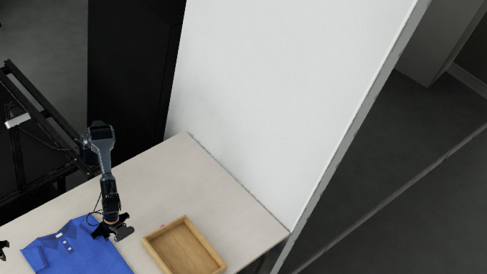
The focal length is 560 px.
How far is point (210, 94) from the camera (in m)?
2.360
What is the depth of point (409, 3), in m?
1.485
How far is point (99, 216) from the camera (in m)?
2.274
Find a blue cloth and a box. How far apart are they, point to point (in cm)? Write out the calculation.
Blue cloth: pixel (81, 271), depth: about 210.9 cm
Box: pixel (173, 249), depth: about 221.7 cm
Difference across the image: about 35.5 cm
Depth difference = 221.7 - 210.9 = 10.8 cm
Distance = sqrt(difference across the image^2 + depth difference^2) = sqrt(35.5^2 + 10.8^2) = 37.1 cm
